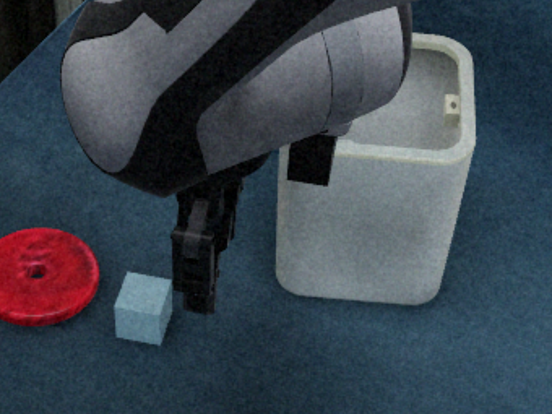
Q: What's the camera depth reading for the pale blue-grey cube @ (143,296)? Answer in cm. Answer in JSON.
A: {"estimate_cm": 101.9}
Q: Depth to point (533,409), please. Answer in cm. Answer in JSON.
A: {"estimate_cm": 100.6}
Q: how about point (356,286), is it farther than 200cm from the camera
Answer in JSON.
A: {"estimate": false}
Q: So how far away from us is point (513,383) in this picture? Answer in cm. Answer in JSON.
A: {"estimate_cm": 102.3}
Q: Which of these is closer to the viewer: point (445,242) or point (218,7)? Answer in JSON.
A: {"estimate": "point (218,7)"}
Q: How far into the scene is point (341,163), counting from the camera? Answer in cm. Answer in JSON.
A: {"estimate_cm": 96.0}
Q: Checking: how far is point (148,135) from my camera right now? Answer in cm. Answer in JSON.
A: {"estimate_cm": 62.2}
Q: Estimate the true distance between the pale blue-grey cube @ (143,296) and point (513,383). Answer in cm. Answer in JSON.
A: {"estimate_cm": 29.0}
